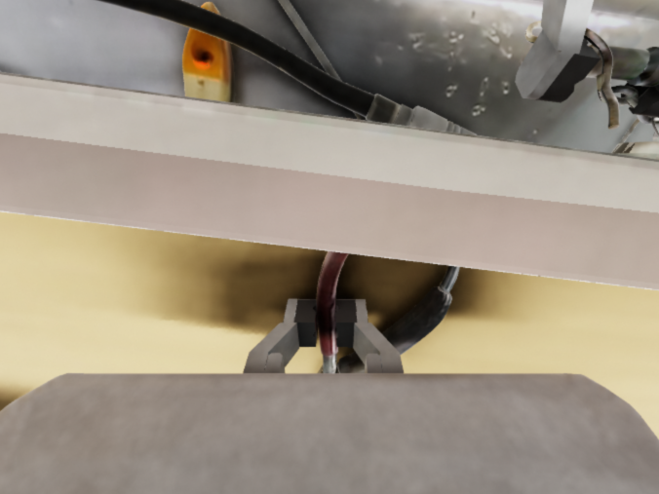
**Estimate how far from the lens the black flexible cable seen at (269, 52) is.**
0.163 m

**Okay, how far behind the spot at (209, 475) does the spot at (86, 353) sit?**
0.094 m

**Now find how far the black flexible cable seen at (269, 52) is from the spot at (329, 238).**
0.169 m

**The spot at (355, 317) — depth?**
0.132 m

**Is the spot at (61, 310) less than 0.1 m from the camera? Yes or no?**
no

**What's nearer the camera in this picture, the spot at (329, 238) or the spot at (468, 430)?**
the spot at (329, 238)

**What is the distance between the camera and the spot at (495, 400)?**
0.089 m

